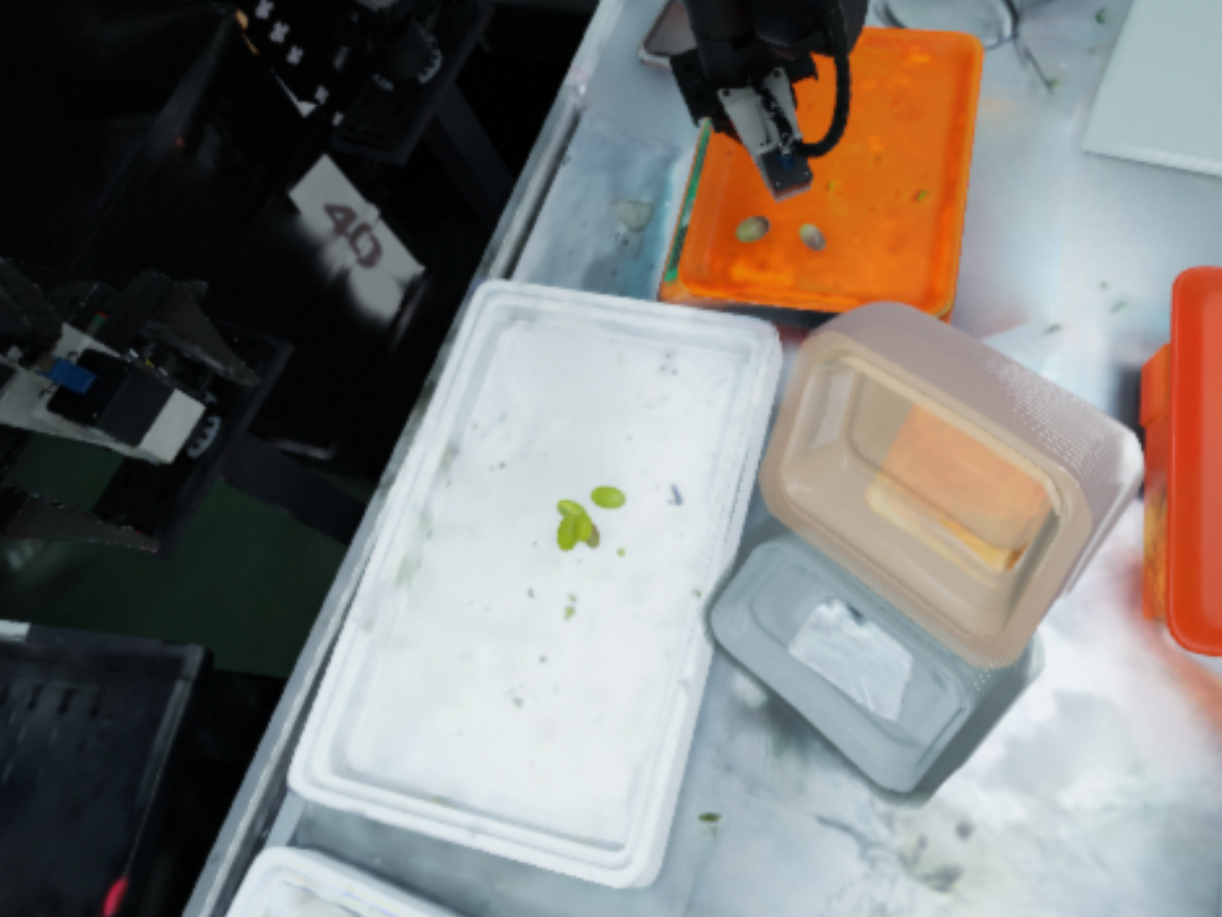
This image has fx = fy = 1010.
### Does the clear tub near (936,438) measure wider than 500mm across?
No.

### Distance of the pale rectangular panel from the lens?
1017mm.

### For the white tray near (543,647) and the clear tub near (936,438), whose distance to the camera is larger?
The white tray.

